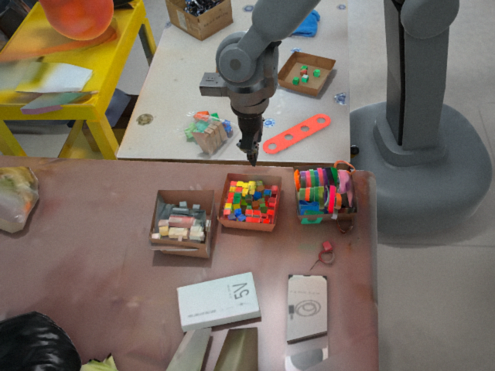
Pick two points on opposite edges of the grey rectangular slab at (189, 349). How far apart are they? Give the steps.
Physical size ≈ 5.1 cm
Endpoints: (180, 344), (204, 357)
Apparent size = √((204 - 180)² + (357 - 344)²) = 27 px
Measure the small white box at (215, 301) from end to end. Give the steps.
Physical size ≈ 15.2 cm
Endpoints: (179, 309), (256, 294)
Apparent size = √((256 - 179)² + (309 - 294)²) = 78 px
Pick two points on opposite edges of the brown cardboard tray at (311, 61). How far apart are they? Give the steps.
Physical size ≈ 13.2 cm
Endpoints: (282, 66), (326, 78)
Apparent size = √((326 - 282)² + (78 - 66)²) = 46 px
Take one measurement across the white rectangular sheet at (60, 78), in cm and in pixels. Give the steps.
Physical size ≈ 17.6 cm
Endpoints: (22, 77), (88, 79)
Apparent size = √((88 - 22)² + (79 - 77)²) = 66 px
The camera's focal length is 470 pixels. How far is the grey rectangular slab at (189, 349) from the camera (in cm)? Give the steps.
Distance = focal length · physical size / apparent size = 470 · 5.1 / 27 = 88.8 cm
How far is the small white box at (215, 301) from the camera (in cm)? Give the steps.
Distance = focal length · physical size / apparent size = 470 · 15.2 / 78 = 91.6 cm
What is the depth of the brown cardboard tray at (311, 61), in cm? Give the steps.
Distance = focal length · physical size / apparent size = 470 · 13.2 / 46 = 134.9 cm
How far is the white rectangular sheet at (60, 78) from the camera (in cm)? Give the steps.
Distance = focal length · physical size / apparent size = 470 · 17.6 / 66 = 125.3 cm
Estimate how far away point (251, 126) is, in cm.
91.6
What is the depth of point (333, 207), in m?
0.994
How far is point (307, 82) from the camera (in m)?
1.331
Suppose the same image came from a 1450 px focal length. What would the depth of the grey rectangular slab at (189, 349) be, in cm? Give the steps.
Distance = focal length · physical size / apparent size = 1450 · 5.1 / 27 = 273.9 cm
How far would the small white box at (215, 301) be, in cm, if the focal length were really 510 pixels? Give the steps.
Distance = focal length · physical size / apparent size = 510 · 15.2 / 78 = 99.4 cm
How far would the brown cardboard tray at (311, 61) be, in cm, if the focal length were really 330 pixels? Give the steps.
Distance = focal length · physical size / apparent size = 330 · 13.2 / 46 = 94.7 cm
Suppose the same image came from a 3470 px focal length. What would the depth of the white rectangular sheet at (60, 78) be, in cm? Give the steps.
Distance = focal length · physical size / apparent size = 3470 · 17.6 / 66 = 925.3 cm
